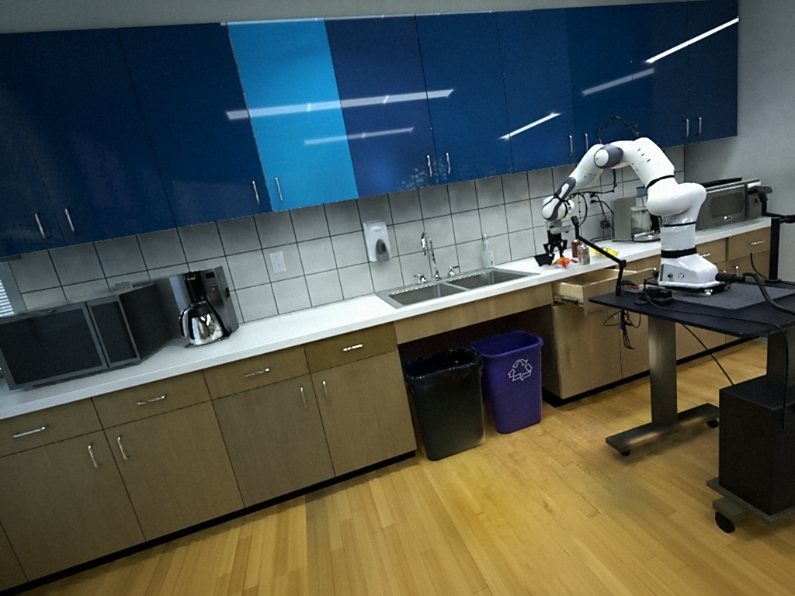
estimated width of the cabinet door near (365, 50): 45cm
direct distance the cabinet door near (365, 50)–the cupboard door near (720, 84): 235cm
